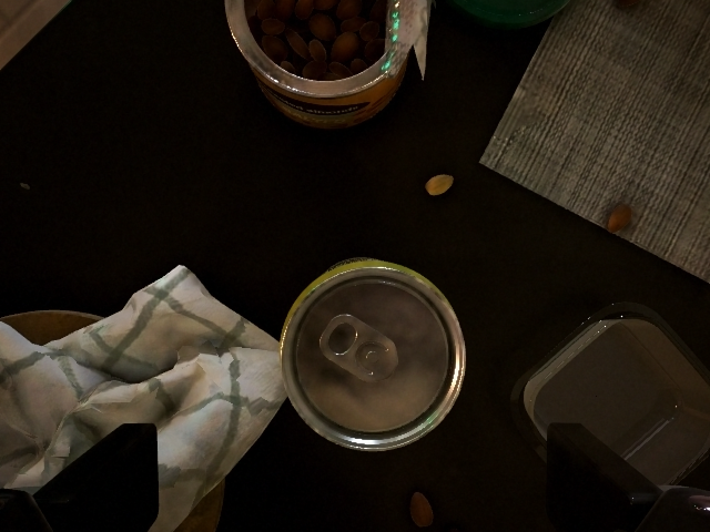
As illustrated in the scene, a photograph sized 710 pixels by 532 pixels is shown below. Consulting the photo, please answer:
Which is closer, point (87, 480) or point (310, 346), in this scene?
point (87, 480)

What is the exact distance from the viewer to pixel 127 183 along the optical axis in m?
0.304

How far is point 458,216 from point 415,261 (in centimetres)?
3.4

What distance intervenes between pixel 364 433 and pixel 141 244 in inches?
7.55

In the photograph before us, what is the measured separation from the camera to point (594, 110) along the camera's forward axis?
0.304 metres

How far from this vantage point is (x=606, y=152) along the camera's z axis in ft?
1.001

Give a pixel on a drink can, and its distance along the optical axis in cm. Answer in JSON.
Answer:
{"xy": [384, 372], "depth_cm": 16.4}

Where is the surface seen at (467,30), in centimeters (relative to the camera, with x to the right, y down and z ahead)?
(6.1, -12.8, 30.5)

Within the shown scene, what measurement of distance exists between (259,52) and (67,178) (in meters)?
0.137

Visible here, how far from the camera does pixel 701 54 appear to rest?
0.305 meters

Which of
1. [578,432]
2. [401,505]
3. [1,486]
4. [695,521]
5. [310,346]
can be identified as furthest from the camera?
[401,505]

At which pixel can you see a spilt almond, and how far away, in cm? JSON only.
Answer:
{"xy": [421, 505], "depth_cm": 30.3}

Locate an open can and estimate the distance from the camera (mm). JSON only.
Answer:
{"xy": [381, 84], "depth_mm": 254}

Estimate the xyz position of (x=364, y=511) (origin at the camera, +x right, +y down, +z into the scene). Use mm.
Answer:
(5, 136, 310)

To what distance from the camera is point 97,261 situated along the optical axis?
1.001ft

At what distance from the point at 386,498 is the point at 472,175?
18.4 centimetres

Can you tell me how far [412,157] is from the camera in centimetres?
30.6

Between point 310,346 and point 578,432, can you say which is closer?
point 578,432

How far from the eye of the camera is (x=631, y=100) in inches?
11.99

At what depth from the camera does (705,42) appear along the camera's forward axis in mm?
304
